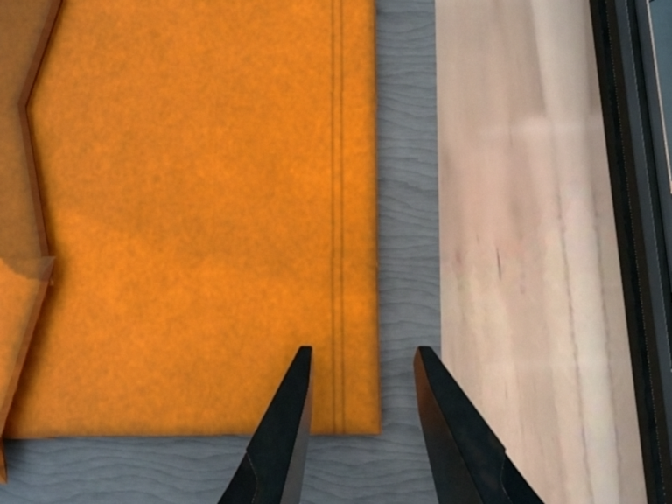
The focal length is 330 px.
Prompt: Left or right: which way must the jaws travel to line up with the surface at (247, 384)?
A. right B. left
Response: B.

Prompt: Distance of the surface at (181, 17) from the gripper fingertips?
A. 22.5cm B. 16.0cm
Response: B.

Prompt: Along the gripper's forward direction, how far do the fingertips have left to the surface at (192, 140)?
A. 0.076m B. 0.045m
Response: A.

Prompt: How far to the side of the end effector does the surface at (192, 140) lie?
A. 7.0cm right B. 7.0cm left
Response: B.

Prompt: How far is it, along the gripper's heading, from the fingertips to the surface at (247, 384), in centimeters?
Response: 0.6cm

